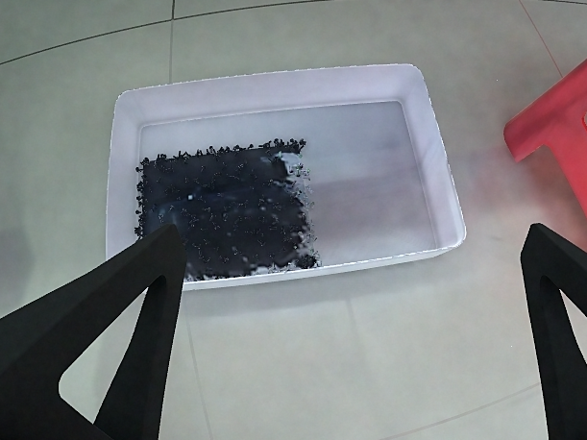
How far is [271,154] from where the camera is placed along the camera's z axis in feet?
2.066

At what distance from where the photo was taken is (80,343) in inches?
2.83

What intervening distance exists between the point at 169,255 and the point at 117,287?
2.6cm

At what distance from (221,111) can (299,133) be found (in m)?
0.137

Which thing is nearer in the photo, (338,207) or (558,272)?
(558,272)

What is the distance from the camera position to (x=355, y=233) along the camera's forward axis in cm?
60.8

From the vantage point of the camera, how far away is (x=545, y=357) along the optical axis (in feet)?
0.288

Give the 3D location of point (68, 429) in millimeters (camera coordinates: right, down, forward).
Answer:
(-45, 41, 65)

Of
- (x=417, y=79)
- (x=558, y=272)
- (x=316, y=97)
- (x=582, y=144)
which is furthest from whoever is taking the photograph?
(x=316, y=97)

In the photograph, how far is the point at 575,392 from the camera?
0.256ft

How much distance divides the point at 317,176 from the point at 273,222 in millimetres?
108

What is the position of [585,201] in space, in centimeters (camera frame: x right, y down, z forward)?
(44.7, -1.9, 51.5)

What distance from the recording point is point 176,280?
0.114 m

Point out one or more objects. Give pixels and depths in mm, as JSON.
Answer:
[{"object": "white plastic box", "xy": [379, 138], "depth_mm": 653}]

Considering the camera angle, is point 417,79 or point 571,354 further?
point 417,79

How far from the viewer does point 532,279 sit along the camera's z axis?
9.7 centimetres

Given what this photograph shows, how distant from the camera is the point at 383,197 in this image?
0.624 metres

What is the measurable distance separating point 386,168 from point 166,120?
0.378 meters
